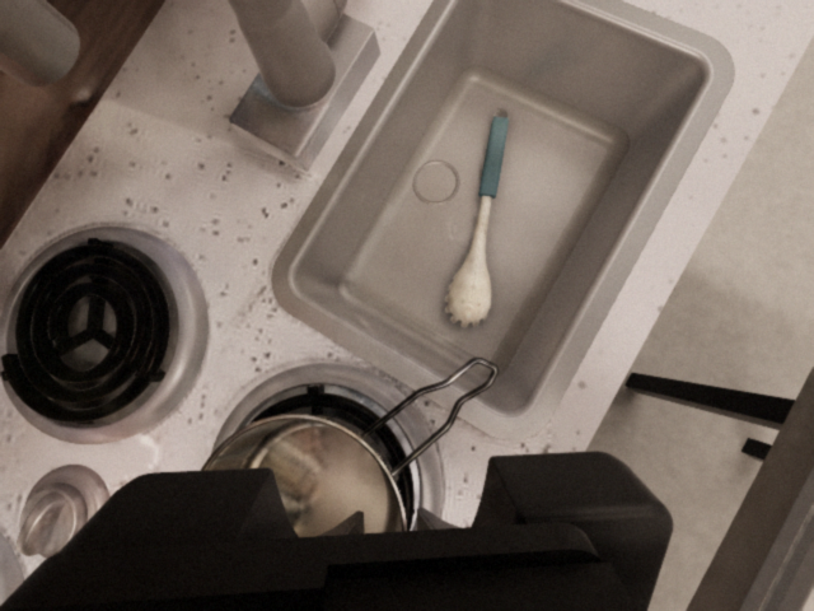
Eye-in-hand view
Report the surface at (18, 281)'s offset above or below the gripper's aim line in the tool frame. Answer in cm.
8.2 cm up
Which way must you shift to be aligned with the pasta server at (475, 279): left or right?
Right
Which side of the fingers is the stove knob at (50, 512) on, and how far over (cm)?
18.9 cm left
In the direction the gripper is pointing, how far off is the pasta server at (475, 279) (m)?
0.124 m
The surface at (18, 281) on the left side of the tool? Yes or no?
Yes
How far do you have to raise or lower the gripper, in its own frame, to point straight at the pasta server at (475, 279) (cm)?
7.6 cm up
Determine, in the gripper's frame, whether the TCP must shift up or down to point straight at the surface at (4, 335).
Up
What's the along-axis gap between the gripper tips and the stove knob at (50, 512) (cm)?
4.3 cm
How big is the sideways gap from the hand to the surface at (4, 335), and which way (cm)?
23.7 cm left
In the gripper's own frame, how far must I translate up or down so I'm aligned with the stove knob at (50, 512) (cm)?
3.4 cm down
